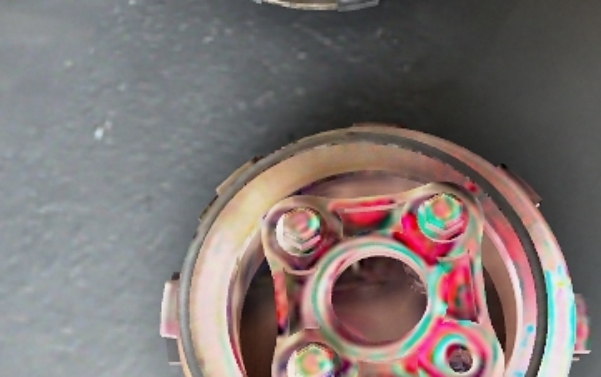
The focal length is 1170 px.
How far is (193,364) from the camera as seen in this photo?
30.7cm

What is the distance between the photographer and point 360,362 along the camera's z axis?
29.3cm

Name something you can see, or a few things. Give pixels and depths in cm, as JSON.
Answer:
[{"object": "toothed clutch plate", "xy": [298, 0], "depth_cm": 37.3}, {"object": "clutch pressure plate assembly", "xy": [303, 301], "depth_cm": 29.9}]

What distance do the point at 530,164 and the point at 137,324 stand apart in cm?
13.0

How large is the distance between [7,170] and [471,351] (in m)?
0.163

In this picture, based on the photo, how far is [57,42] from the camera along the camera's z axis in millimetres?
387

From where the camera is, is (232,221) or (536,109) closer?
(232,221)

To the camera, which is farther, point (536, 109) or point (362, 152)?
point (536, 109)

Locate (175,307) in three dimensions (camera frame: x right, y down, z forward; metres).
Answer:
(-0.034, 0.033, 0.320)

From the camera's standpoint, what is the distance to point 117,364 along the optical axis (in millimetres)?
345

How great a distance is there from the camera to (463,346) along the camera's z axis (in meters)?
0.290

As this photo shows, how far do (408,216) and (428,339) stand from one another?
33mm

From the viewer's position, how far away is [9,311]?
1.155ft

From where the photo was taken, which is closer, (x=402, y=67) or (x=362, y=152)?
(x=362, y=152)

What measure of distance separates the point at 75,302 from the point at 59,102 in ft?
0.224

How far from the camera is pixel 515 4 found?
38.5 cm

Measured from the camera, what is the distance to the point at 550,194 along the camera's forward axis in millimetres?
359

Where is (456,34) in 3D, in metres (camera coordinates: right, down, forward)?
(0.051, -0.050, 0.382)
